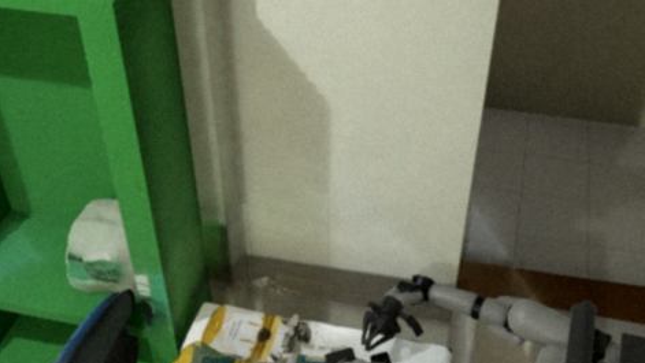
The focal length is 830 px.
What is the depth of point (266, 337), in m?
2.163
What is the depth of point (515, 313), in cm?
179.6
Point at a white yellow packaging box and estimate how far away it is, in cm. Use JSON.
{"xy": [263, 334], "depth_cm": 217.0}
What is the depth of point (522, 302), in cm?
180.6
